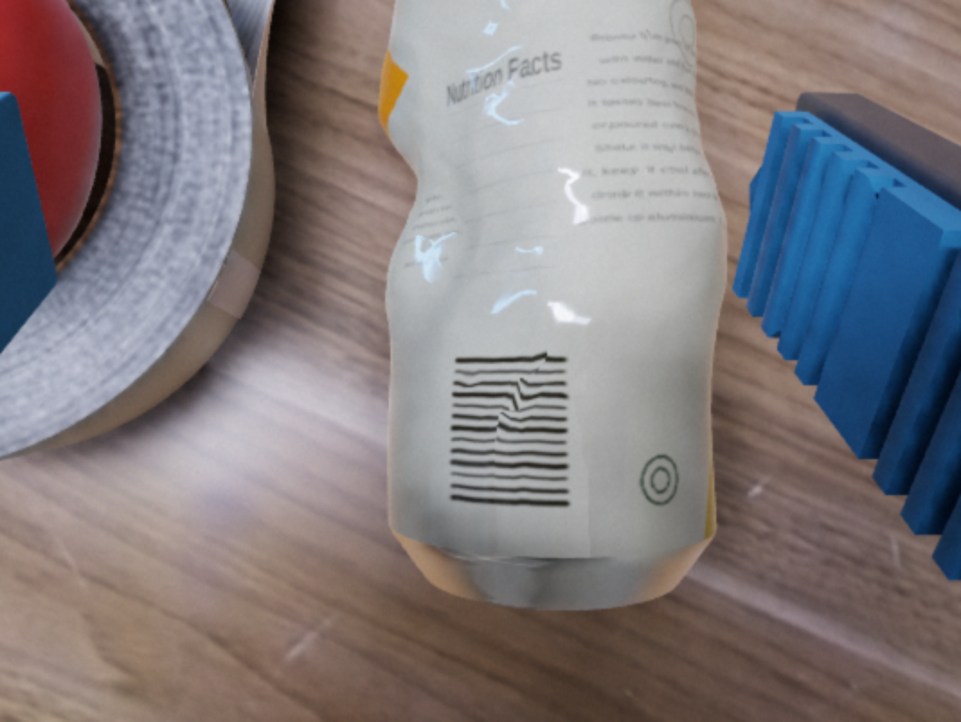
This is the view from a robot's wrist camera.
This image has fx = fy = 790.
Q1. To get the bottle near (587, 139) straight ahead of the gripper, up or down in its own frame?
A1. down

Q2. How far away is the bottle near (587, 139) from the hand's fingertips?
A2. approx. 2.5 in

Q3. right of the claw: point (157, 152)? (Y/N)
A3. N

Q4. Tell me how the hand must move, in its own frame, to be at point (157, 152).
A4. left 1.9 in, down 0.8 in and forward 2.8 in

